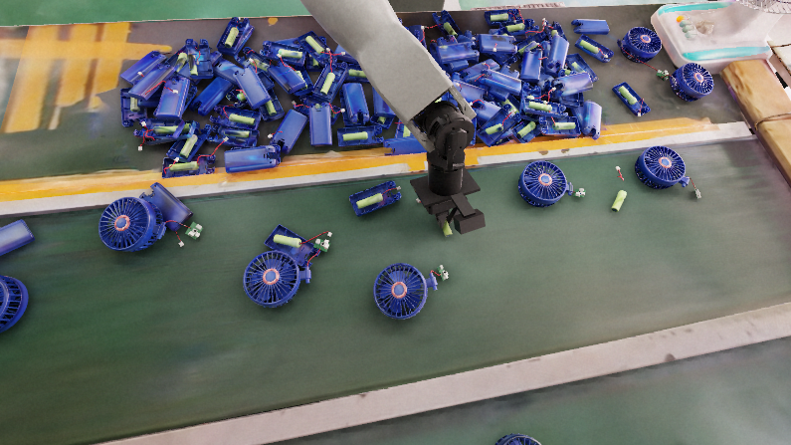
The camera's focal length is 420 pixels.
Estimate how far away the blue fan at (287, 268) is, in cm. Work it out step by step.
Physical size ≈ 7.2 cm
Opposite edges: (283, 252), (294, 295)
Apparent size = √((294 − 283)² + (295 − 252)²) = 44 px
Distance from the camera = focal length × physical size ÷ apparent size = 420 × 7.2 ÷ 44 = 68.7 cm
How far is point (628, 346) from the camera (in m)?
0.716
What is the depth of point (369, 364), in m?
0.670
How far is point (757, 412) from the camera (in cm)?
70.4
